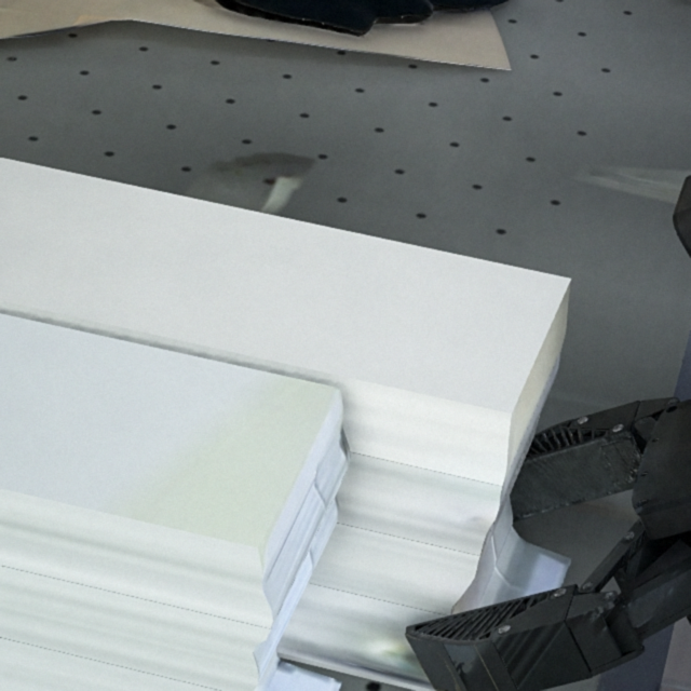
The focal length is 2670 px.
Along the viewing direction, how far away is the spot at (632, 132)?

roughly 1408 millimetres

What is the depth value of the spot at (545, 381)?

roughly 1009 millimetres

Distance, the spot at (545, 381) to the spot at (335, 400)?

roughly 110 millimetres

Can you measure the spot at (632, 132) to the spot at (546, 76)?

roughly 72 millimetres

Report the depth value at the spot at (167, 642).

roughly 885 millimetres

As seen in the photo, which lies farther from the camera: the spot at (335, 400) or the spot at (546, 76)?

the spot at (546, 76)

What's the z-distance of the spot at (77, 338) from the camera?

roughly 950 millimetres

What's the range from the camera to the spot at (519, 676)?

roughly 949 millimetres

